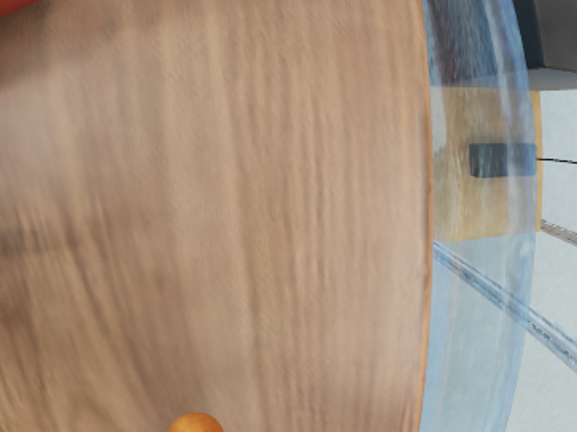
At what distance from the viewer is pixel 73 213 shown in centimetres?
9.9

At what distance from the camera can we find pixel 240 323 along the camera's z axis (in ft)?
0.36

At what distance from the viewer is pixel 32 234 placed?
99 mm

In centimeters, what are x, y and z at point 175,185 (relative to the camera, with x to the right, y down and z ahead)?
(-2.9, -0.8, 10.1)

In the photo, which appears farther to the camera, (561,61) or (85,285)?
(561,61)

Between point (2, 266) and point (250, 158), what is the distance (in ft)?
0.27

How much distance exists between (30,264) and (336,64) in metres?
0.10

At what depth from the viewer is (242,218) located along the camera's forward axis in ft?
0.34

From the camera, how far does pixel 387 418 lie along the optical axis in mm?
124

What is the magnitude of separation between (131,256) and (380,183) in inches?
2.79

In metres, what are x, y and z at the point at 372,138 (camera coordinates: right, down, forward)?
(0.022, -0.021, 0.104)

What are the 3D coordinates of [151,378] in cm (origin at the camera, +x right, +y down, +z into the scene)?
(-4.2, 5.0, 11.2)

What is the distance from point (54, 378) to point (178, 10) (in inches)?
4.69

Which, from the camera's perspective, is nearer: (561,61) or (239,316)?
(239,316)

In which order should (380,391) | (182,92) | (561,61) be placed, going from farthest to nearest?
(561,61), (380,391), (182,92)

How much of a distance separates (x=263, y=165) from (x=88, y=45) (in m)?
0.06

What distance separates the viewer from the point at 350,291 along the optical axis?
0.11 m

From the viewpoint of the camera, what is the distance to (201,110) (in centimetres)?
9.8

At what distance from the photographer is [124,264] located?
0.10 metres

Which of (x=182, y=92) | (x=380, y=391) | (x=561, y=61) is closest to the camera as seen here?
(x=182, y=92)

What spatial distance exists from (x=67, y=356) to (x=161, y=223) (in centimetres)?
5.5

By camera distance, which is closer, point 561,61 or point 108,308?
point 108,308

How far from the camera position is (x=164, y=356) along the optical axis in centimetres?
11.0
